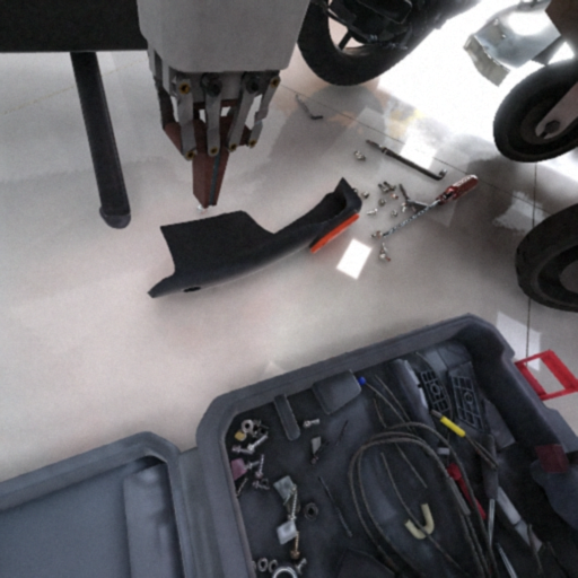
1. The black cables at (456, 499) — depth?
1) 10.7cm
2) 5.0cm
3) 22.9cm
4) 49.2cm
3
2. Work out how far the point at (286, 457) is from the camera's viewpoint.
1) 25.2cm
2) 12.5cm
1
3. Is distance camera to the point at (31, 237) smaller than 19cm?
1) Yes
2) No
2
